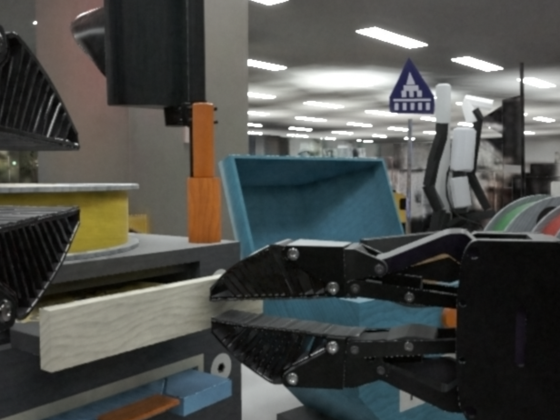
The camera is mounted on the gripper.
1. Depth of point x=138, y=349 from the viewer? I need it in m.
It's 0.362 m away.
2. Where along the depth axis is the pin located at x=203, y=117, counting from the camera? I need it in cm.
I'd estimate 41.7 cm.
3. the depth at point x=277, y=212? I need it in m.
Point x=277, y=212 sits about 0.635 m away.
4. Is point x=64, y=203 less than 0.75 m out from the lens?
Yes.
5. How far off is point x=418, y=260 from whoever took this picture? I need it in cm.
Looks like 28.9 cm.
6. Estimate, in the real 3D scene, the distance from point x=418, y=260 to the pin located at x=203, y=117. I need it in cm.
My estimate is 19.2 cm.
